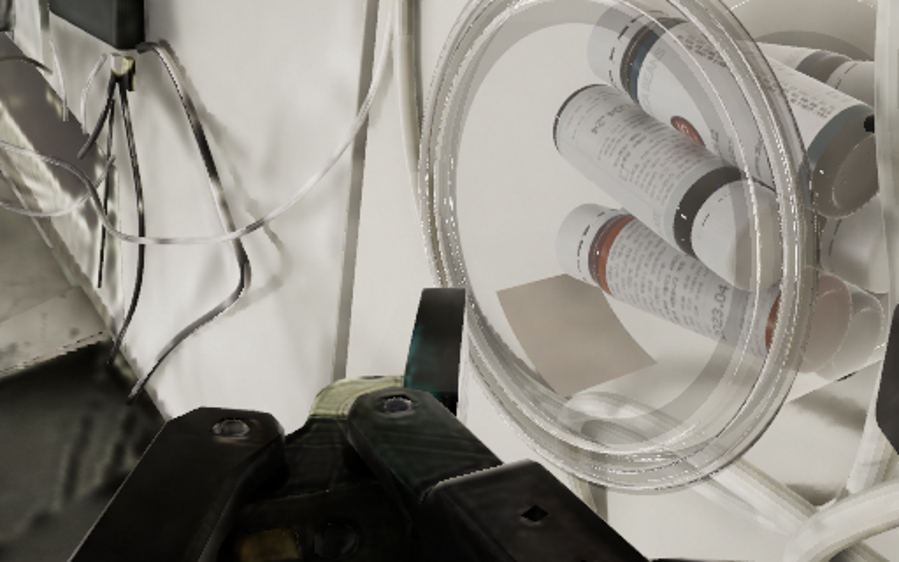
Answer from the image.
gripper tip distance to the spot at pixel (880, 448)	8.0cm
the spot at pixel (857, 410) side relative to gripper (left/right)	right
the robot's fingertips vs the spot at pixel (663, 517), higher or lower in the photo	higher
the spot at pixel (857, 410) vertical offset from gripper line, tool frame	6.0cm down
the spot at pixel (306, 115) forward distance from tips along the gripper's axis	33.4cm
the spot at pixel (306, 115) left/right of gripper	left
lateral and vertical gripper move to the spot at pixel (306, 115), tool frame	11.9cm left / 4.3cm down
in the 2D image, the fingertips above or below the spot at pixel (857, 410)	above
